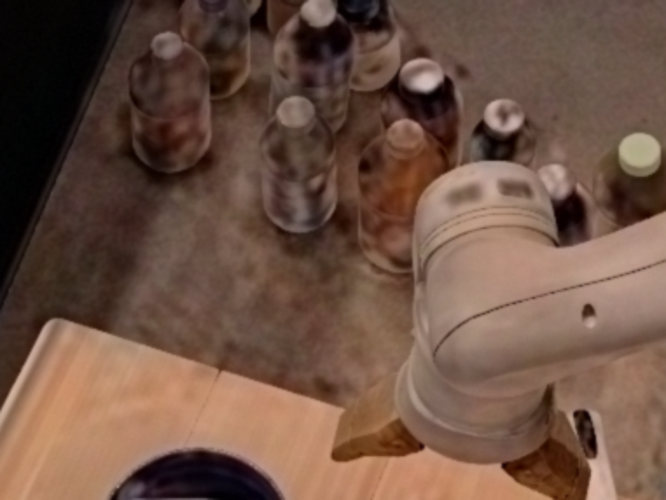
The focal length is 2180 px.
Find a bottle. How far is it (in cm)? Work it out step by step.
Position in the image: (166, 128)
Edge pixels: (129, 103), (209, 101)
Span in the image = √((209 − 129)² + (103 − 101)²) = 80 px
Physical span ≈ 8.3 cm
Distance = focal length × physical span / span in the image = 2180 × 8.3 / 80 = 226.2 cm
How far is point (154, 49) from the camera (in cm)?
220.9
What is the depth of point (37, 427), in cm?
168.5
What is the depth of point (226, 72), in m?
2.33
